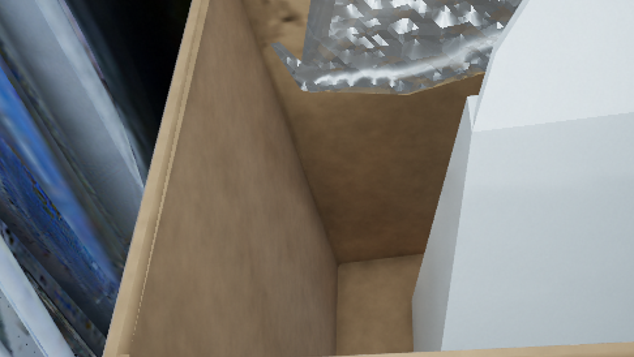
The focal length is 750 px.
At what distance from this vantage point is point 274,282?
0.408 meters

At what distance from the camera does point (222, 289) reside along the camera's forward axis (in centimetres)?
32.1

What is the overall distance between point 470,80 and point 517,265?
160 mm

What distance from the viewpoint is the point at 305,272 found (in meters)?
0.489

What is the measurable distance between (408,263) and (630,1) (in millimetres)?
363

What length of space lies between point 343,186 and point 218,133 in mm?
208

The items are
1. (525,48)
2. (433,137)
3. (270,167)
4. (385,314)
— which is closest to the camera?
(525,48)

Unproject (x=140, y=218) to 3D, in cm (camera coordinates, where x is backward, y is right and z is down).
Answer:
(-26.2, -6.2, 1.4)

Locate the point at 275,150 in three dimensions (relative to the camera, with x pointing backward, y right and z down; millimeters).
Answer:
(-445, -25, -17)

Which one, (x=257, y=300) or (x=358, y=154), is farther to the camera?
(x=358, y=154)

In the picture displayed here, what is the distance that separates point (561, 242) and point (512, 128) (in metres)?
0.066

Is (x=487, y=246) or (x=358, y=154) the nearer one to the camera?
(x=487, y=246)

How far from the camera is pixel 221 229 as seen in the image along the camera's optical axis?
0.329 m

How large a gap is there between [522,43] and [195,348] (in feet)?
0.546

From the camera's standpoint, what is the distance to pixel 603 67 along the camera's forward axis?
0.270 m

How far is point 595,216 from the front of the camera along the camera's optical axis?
0.308 metres

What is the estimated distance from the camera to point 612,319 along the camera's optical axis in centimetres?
34.8

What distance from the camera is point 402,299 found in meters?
0.578

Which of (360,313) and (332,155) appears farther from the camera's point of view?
(360,313)

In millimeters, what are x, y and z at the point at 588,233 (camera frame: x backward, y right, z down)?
(-315, 115, 23)

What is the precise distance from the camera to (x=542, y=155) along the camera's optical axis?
0.291 meters

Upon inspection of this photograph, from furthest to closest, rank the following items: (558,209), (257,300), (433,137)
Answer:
(433,137)
(257,300)
(558,209)
